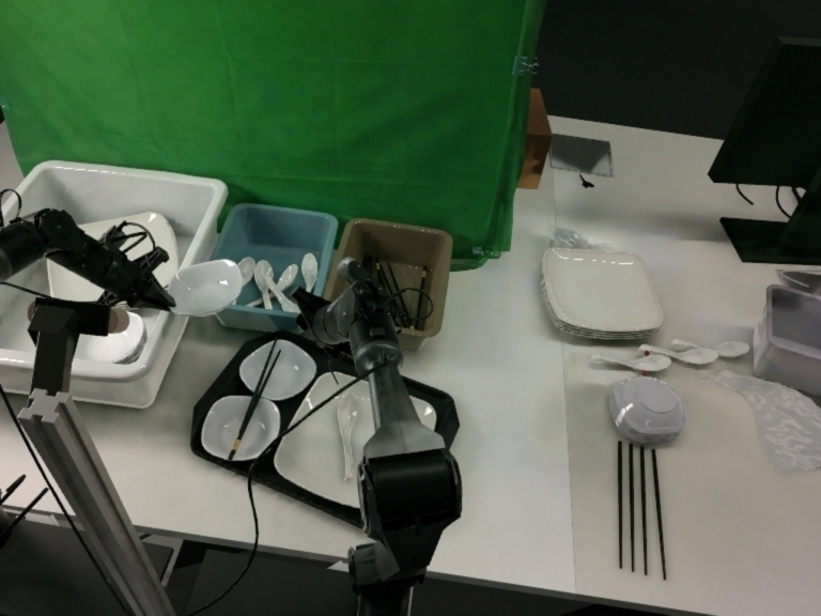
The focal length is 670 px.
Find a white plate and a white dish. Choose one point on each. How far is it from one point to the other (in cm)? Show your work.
White plate: pixel (583, 277), depth ≈ 147.2 cm
White dish: pixel (639, 394), depth ≈ 122.1 cm
Difference in the image plane ≈ 22.6 cm
Depth difference = 147.2 − 122.1 = 25.1 cm
Total distance = √(difference in the image plane² + depth difference²) = √(22.6² + 25.1²) = 33.8 cm
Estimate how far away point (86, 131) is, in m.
1.362
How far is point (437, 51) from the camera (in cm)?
118.9
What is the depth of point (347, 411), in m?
1.196
